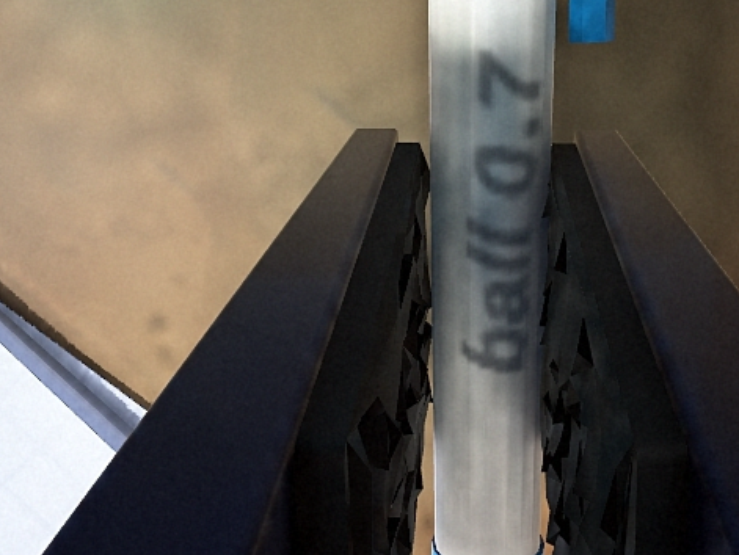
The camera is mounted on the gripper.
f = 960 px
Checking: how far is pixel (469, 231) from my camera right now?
7.7 centimeters
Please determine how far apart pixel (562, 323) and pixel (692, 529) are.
3.0 centimeters
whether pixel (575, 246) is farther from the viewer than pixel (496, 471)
no
